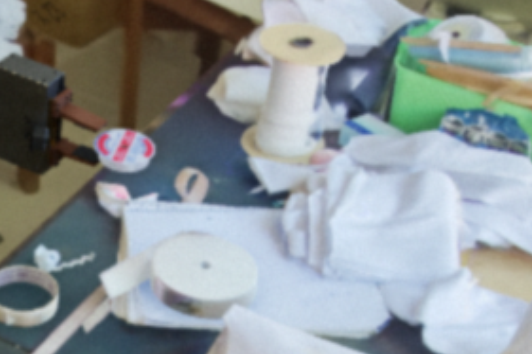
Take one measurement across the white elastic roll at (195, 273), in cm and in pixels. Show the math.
True size ≈ 15.1 cm
Endpoints: (127, 258), (257, 287)
Size in the image = √((257 - 127)² + (287 - 258)²) = 133 px
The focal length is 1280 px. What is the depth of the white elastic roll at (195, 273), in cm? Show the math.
Depth = focal length · true size / size in the image = 1280 · 15.1 / 133 = 145.3 cm
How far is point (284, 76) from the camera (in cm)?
166.7
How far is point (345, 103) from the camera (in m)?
1.807
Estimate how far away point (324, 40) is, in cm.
167.9
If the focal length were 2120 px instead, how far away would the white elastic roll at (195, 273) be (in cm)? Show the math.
Depth = focal length · true size / size in the image = 2120 · 15.1 / 133 = 240.7 cm
